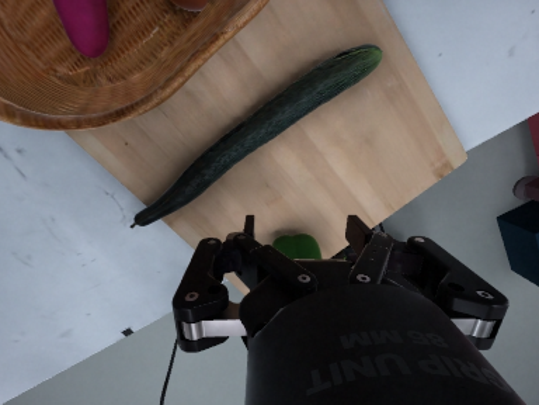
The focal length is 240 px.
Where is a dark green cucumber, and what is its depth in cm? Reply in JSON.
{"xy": [358, 59], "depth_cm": 24.1}
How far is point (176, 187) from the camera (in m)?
0.282
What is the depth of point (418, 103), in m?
0.289
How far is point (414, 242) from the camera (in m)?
0.146
